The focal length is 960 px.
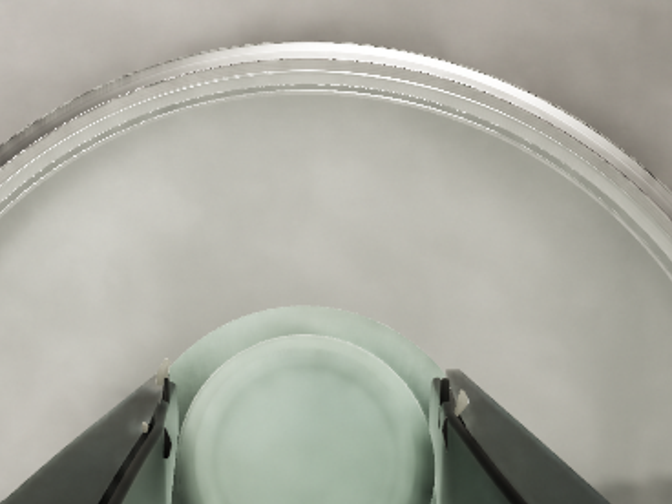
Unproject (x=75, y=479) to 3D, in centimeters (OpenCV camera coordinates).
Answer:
(-2.6, 2.3, 9.5)

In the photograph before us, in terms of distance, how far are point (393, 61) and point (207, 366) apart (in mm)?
68

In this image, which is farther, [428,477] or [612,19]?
[612,19]

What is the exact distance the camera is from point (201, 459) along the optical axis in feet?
0.353

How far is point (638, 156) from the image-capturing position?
199 mm

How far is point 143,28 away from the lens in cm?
20.5

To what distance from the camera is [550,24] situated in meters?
0.209

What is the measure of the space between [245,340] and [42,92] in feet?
0.299

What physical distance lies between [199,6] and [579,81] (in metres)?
0.082

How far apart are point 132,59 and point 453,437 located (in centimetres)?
12.7

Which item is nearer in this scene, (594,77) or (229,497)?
(229,497)

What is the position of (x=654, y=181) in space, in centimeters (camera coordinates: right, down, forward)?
(5.3, -1.2, 16.5)

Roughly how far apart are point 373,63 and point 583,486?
9.7 cm

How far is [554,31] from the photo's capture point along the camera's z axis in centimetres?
20.8

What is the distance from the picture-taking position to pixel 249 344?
0.138 metres

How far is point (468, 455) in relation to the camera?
10.2 centimetres

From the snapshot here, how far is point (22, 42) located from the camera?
20.3cm

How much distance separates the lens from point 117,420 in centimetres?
10.9

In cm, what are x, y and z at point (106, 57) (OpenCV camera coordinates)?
(-4.9, -4.2, 20.3)

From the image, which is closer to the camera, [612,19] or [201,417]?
[201,417]
